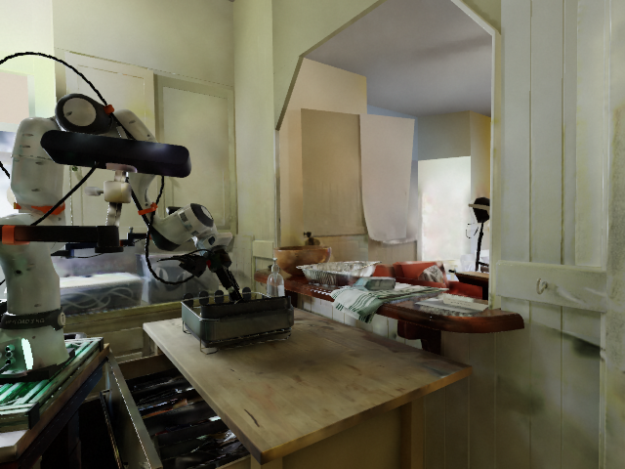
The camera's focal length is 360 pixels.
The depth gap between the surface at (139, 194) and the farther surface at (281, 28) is 82.2 centimeters.
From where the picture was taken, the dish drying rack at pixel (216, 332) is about 109.2 centimeters away.
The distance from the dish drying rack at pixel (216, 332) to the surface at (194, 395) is 28.3 centimeters.
